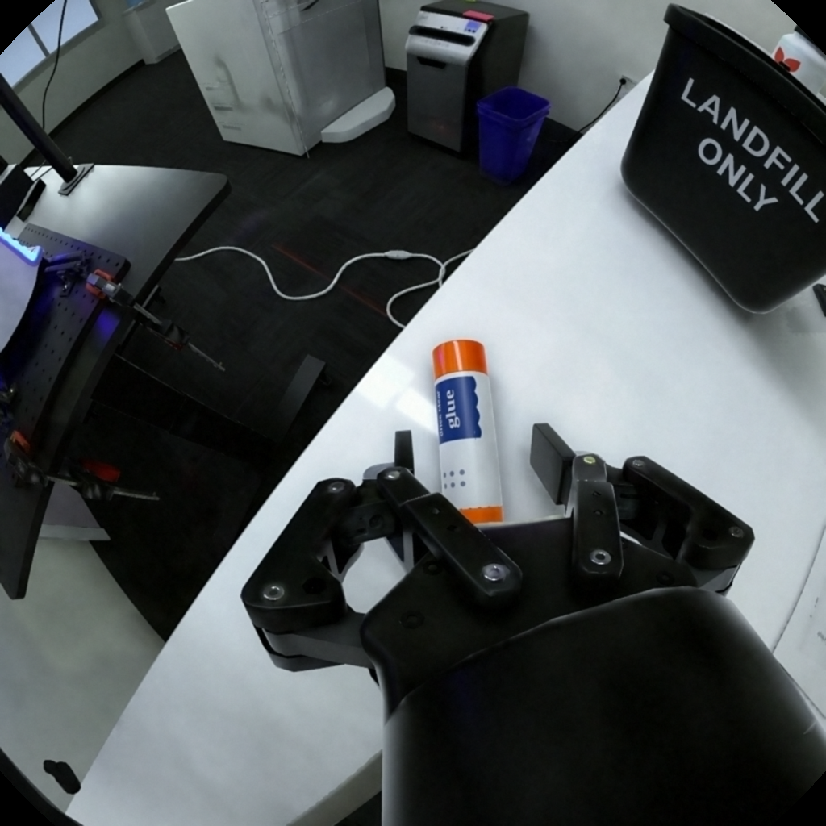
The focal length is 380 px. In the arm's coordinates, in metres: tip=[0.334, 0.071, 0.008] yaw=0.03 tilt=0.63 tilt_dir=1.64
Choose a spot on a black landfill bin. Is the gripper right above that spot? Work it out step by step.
Black landfill bin: pixel (719, 115)
Where the gripper would land: (467, 448)
Offset right in the picture ≈ 0.165 m
Offset up in the picture ≈ 0.159 m
Picture right, in the arm's axes = (cos(yaw), sin(yaw)) = (cos(0.03), sin(0.03)) = (1.000, 0.030)
Picture up, in the arm's axes = (-sin(yaw), cos(yaw)) = (-0.030, 1.000)
Move = offset right × picture right + offset up × picture up = 0.165 × (1.000, 0.030) + 0.159 × (-0.030, 1.000) = (0.160, 0.164) m
New position = tip + move = (0.334, 0.071) + (0.160, 0.164) = (0.494, 0.235) m
Distance to move = √(0.160² + 0.164²) = 0.229 m
Lined up (within 0.02 m)? 0.229 ≥ 0.02, so no
